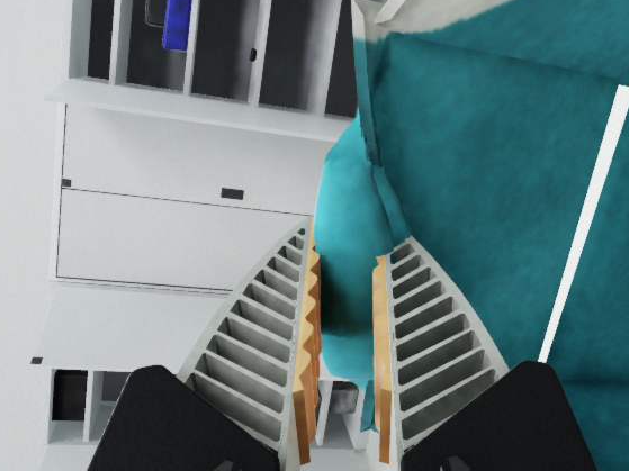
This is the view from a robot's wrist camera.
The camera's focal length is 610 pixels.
Q: Please tell me the depth of the point at (567, 133) as seen from the camera. Answer in inches. No need to be exact. Use a full sentence.
A: The range from the camera to the point at (567, 133) is 5 inches.
Q: How far back from the lens is the point at (324, 315)? Answer in inches. No need to be exact. Use a full sentence.
A: Measured from the camera, the point at (324, 315) is 4 inches away.
Q: From the camera, how far is the point at (250, 361)? Answer in inches. No need to be exact. Use a full sentence.
A: From the lens, the point at (250, 361) is about 3 inches away.
Q: I'd like the distance from the camera to the point at (522, 248). Answer in inches. No need to be exact. Use a full sentence.
A: The z-distance from the camera to the point at (522, 248) is 5 inches.
Q: Which sits further from the lens, the point at (330, 218) or the point at (619, 207)? Use a full sentence.
A: Checking the point at (619, 207) against the point at (330, 218), the farther from the camera turns out to be the point at (619, 207).
Q: Camera distance of the point at (470, 253)? Answer in inches. No need to be exact. Use a full sentence.
A: The depth of the point at (470, 253) is 5 inches.
Q: Quick check: how far is the point at (619, 207) from the point at (522, 248)? Answer in inches. No need to be exact. Use a full sentence.
A: distance from the point at (619, 207) to the point at (522, 248) is roughly 1 inch
Q: how far is the point at (567, 133) from the point at (250, 361) in real life
Answer in inches. No need to be exact. Use a full sentence.
A: The point at (250, 361) and the point at (567, 133) are 4 inches apart.
